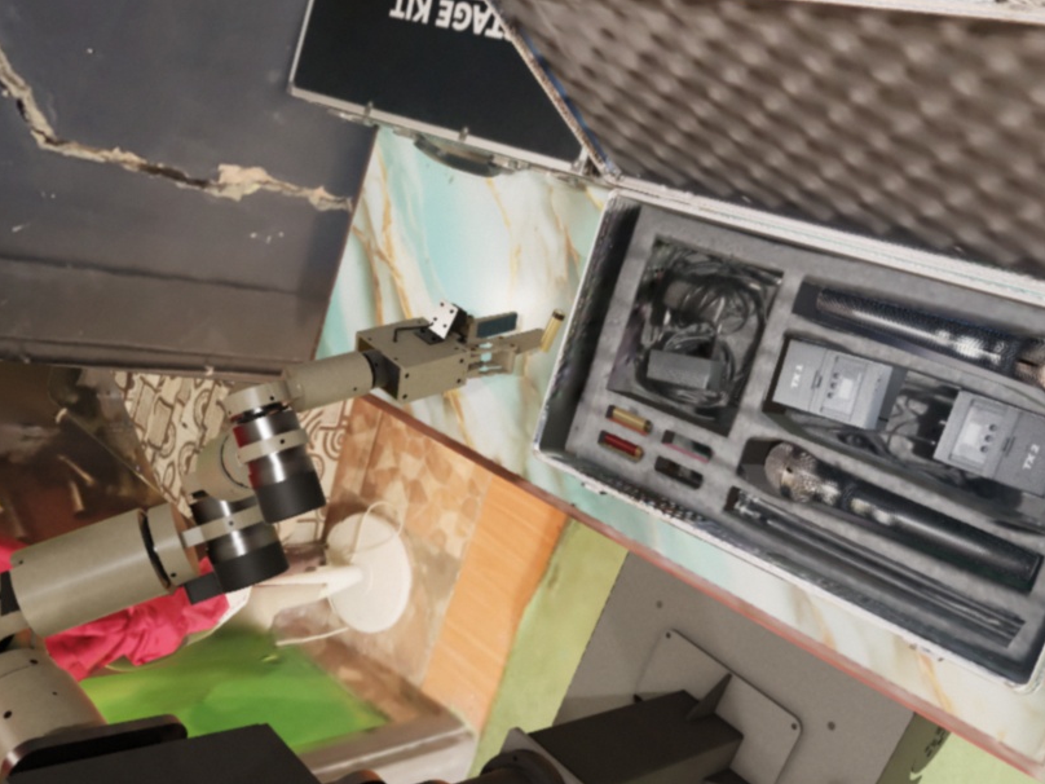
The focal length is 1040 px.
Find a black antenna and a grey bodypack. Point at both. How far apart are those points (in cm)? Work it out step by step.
Black antenna: pixel (774, 524), depth ≈ 93.4 cm
Grey bodypack: pixel (1019, 448), depth ≈ 81.3 cm
Difference across the image ≈ 17.8 cm
Depth difference = 93.4 - 81.3 = 12.1 cm
Total distance = sqrt(difference across the image^2 + depth difference^2) = sqrt(17.8^2 + 12.1^2) = 21.5 cm
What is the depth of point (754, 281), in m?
0.988
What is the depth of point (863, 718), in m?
1.420
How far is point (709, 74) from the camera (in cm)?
74.7
